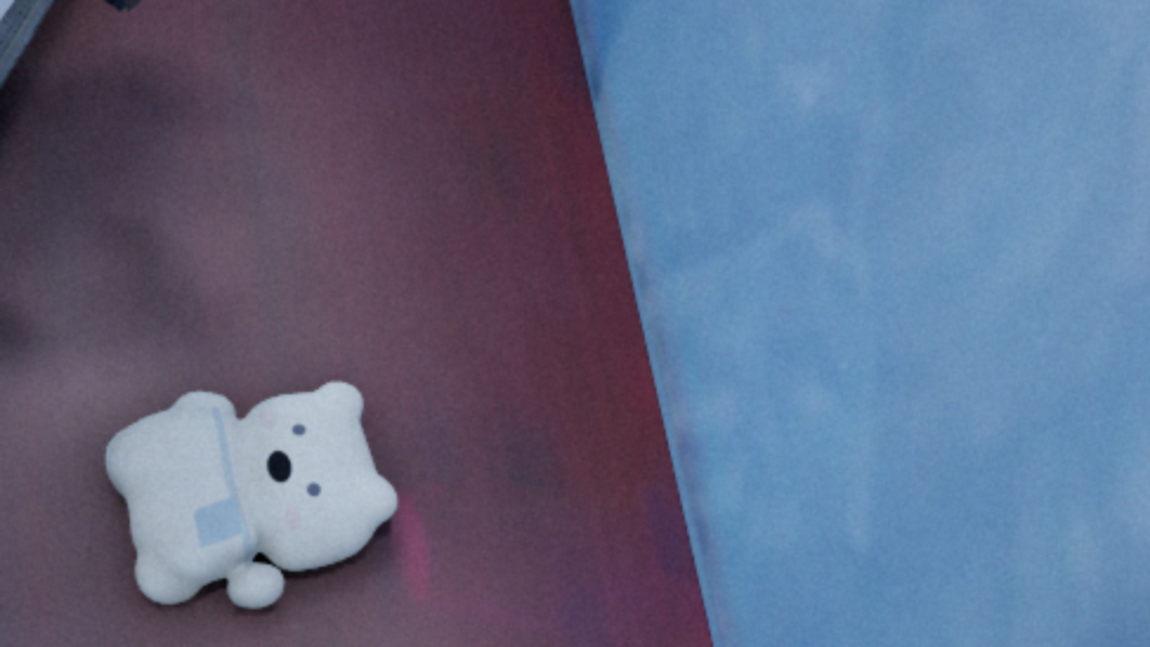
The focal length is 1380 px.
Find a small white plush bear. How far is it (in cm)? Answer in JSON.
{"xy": [282, 485], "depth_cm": 37.7}
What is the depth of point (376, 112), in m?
0.462
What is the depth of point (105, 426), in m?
0.393
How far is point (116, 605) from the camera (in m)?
0.376
